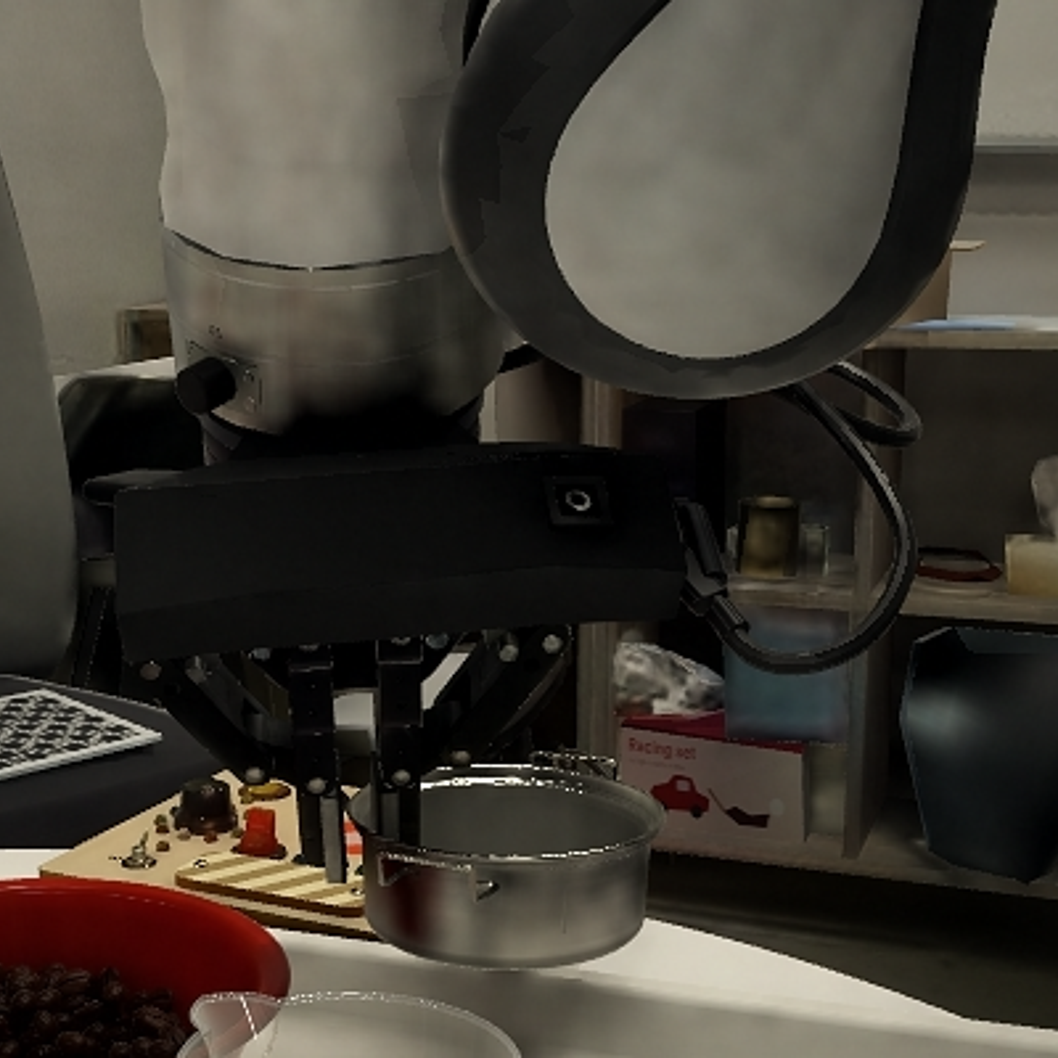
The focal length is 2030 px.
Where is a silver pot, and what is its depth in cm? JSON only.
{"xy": [546, 847], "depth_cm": 67.9}
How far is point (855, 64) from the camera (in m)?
0.36
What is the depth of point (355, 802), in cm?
64.3
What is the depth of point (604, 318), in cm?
38.6
